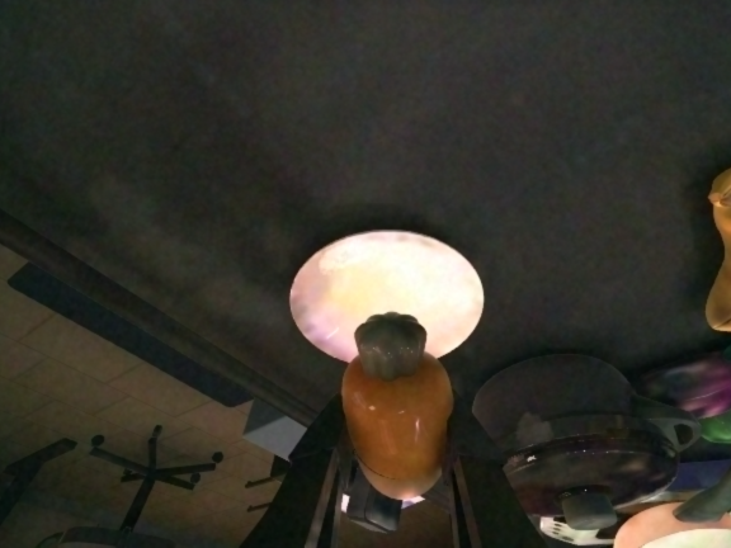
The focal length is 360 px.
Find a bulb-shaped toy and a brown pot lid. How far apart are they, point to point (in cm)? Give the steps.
Bulb-shaped toy: at (395, 456), depth: about 10.5 cm
Brown pot lid: at (571, 482), depth: about 20.1 cm
Gap in the image plane: about 11.6 cm
Depth gap = 20.1 - 10.5 = 9.6 cm
Straight-line distance = sqrt(gap in the image plane^2 + depth gap^2) = sqrt(11.6^2 + 9.6^2) = 15.1 cm
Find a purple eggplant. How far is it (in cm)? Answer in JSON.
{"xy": [720, 377], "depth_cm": 21.6}
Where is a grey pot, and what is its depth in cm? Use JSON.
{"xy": [541, 407], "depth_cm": 20.4}
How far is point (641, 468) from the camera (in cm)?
19.2
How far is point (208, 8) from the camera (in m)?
0.119
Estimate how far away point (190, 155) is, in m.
0.151
